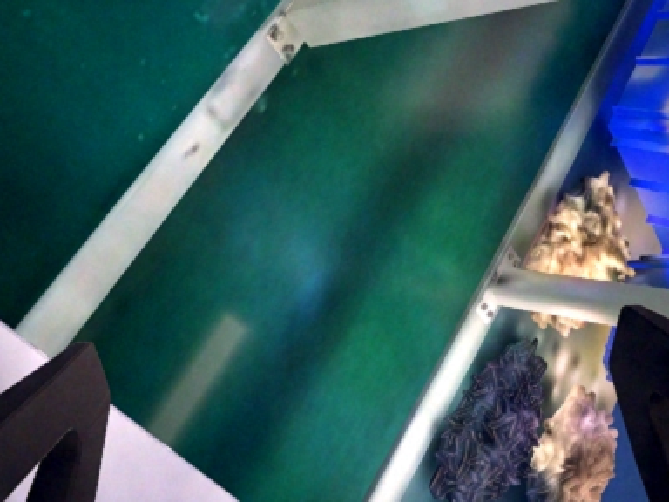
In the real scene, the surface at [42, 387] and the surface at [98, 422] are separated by 2 centimetres, point to point.
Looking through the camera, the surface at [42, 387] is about 10 centimetres away.
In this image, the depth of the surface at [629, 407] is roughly 11 centimetres.
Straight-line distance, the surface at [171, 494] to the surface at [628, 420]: 15 centimetres.
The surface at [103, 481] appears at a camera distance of 19 centimetres.
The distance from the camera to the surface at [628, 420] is 11 centimetres.
